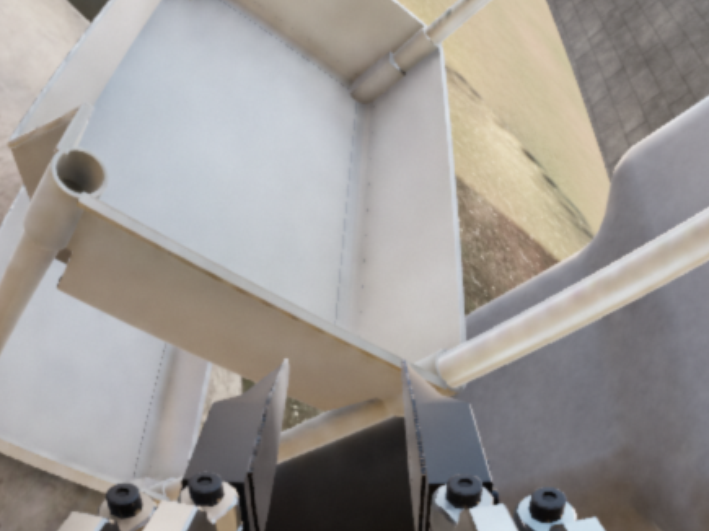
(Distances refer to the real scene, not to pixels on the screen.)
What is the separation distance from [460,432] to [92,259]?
134 millimetres

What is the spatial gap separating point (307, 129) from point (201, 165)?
0.305 feet

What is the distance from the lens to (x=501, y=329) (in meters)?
0.214

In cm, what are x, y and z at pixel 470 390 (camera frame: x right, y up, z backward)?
(7.6, -8.2, -39.5)

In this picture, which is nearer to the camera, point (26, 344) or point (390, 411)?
point (390, 411)

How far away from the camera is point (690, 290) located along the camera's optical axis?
0.270m

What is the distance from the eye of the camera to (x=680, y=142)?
324 millimetres

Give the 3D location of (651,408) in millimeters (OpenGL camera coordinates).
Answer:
(141, -68, -265)

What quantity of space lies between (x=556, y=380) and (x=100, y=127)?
0.277m

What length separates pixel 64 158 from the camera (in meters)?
0.166

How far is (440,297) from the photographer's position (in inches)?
10.66

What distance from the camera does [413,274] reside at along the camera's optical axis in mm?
293

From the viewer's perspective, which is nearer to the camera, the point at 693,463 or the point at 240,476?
the point at 240,476

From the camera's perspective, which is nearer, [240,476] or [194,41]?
[240,476]

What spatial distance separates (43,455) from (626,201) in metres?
0.391

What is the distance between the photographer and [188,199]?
0.278 m

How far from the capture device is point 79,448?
421 mm
